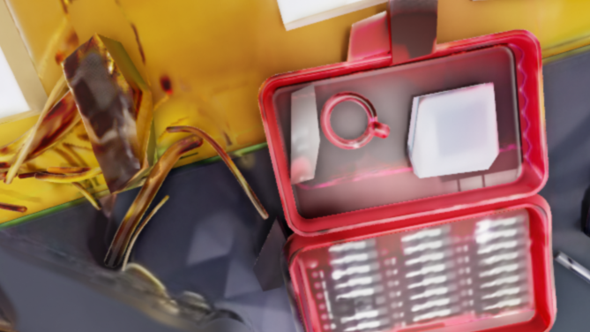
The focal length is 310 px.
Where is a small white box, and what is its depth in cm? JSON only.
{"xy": [466, 147], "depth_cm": 18.3}
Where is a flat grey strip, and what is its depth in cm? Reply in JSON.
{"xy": [306, 115], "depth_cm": 18.5}
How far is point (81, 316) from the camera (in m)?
0.22
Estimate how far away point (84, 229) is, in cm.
20.5
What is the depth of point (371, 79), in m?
0.19
